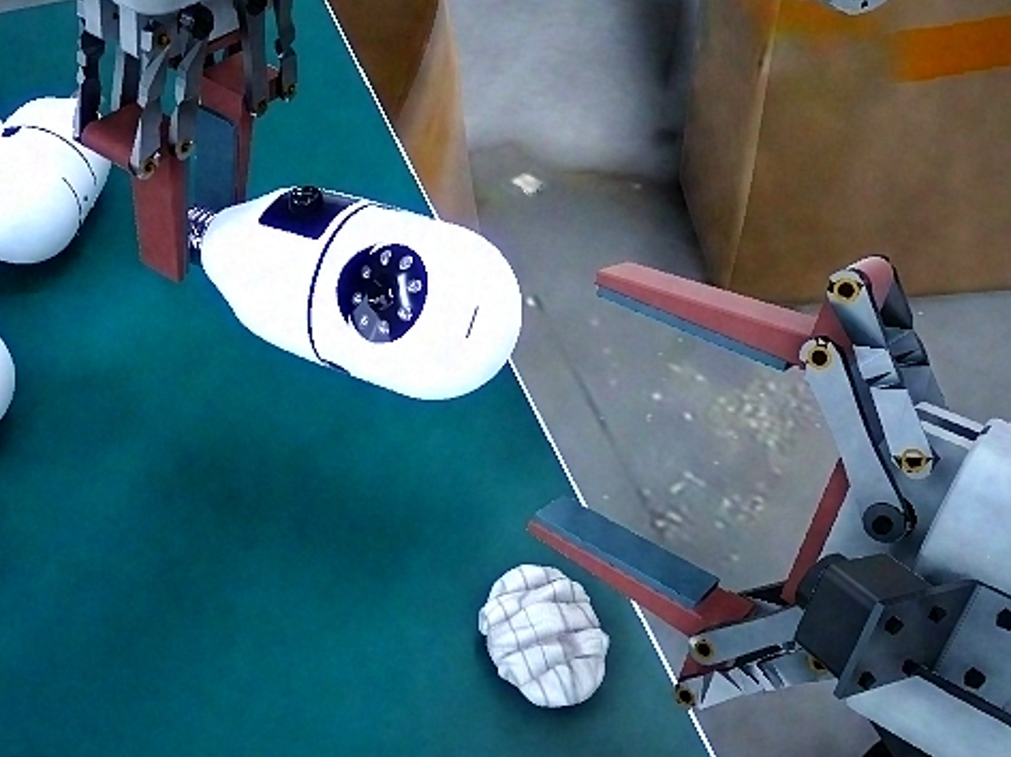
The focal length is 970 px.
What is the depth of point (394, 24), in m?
1.370
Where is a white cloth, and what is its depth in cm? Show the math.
Pixel: (558, 668)
Opposite edges: (511, 569), (578, 703)
Span in the image = sqrt((578 - 511)^2 + (703 - 569)^2) = 150 px
Actual span ≈ 5.7 cm
Distance from the camera = focal length * actual span / span in the image = 970 * 5.7 / 150 = 36.9 cm
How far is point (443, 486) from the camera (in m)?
0.434
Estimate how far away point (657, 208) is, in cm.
174.8
